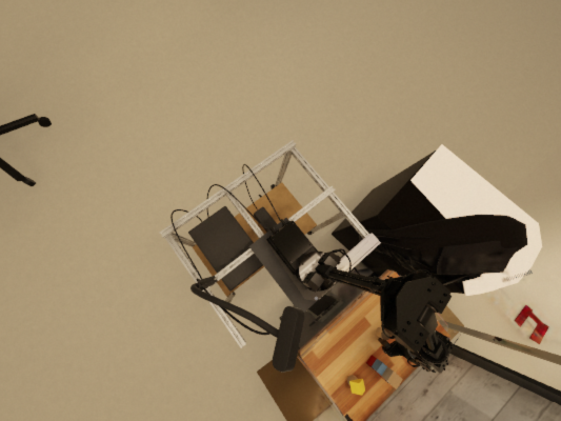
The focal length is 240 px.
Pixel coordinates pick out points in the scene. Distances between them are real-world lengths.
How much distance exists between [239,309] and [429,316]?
0.950 ft

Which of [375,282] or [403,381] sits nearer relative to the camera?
[375,282]

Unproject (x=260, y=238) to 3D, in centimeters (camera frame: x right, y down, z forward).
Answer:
(-6.7, 8.5, 72.5)

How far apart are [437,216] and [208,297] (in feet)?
2.82

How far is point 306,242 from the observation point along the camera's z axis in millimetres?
688

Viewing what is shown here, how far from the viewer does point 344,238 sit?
4.102 feet

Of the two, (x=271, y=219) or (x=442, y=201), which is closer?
(x=442, y=201)

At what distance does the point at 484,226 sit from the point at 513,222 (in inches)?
4.88

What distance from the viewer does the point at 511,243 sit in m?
0.89

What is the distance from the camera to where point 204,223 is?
80.3 cm

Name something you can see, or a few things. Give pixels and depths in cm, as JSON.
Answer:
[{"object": "large box", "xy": [424, 199], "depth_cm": 91.9}, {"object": "black jacket", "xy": [451, 262], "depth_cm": 82.5}]

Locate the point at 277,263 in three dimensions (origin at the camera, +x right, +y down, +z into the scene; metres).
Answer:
(-0.014, 0.160, 0.715)

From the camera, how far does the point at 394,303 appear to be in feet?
1.19

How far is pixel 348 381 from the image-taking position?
2.245ft

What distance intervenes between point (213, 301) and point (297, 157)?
580mm

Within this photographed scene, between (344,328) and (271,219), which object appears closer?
(344,328)

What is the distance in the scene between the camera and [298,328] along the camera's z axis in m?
0.36

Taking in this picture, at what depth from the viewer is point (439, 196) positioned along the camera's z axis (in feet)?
3.04
